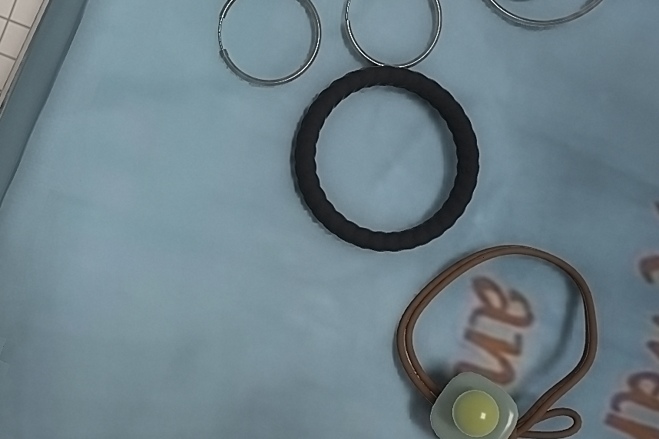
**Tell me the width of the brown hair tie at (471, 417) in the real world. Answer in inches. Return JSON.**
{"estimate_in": 2.3}

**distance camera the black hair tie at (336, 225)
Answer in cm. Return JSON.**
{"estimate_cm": 21.2}

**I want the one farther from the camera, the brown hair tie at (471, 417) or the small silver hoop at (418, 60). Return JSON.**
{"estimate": "small silver hoop"}

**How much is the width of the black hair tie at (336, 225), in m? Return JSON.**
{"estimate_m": 0.055}

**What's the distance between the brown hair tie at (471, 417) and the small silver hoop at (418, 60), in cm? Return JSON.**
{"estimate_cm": 10.5}

